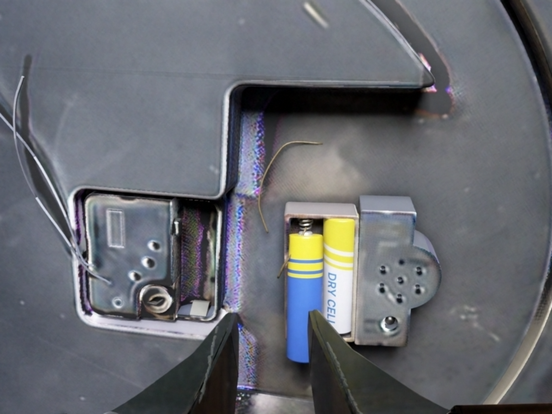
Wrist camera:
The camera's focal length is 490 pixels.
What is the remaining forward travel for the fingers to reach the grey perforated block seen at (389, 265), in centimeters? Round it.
Along where the gripper points, the separation between its tips and the grey perforated block seen at (389, 265) is 3cm.
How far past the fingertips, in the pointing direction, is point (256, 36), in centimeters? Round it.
To be level with point (256, 36), the gripper must still advance 7cm.
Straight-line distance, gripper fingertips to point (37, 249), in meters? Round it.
The distance from the fingertips to point (37, 249) is 0.11m.
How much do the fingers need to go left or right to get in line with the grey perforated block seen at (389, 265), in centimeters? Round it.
The off-center distance of the grey perforated block seen at (389, 265) from the gripper centerline is 5cm to the right.
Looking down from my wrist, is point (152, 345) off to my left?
yes
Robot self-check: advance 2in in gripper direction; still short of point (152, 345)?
no
